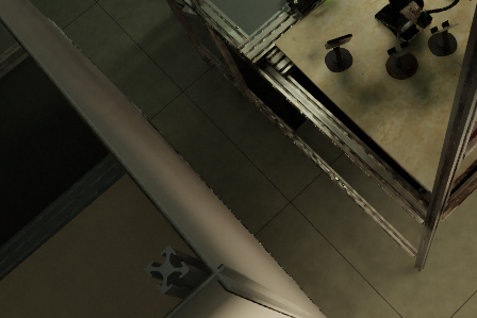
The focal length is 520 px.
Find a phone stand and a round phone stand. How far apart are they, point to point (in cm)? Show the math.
Phone stand: pixel (400, 64), depth ≈ 154.5 cm
Round phone stand: pixel (338, 57), depth ≈ 156.1 cm
Gap in the image plane ≈ 18.7 cm
Depth gap = 156.1 - 154.5 = 1.6 cm
Distance = √(gap in the image plane² + depth gap²) = √(18.7² + 1.6²) = 18.8 cm
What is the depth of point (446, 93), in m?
1.51
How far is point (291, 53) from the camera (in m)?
1.63
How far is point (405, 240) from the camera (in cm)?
198.2
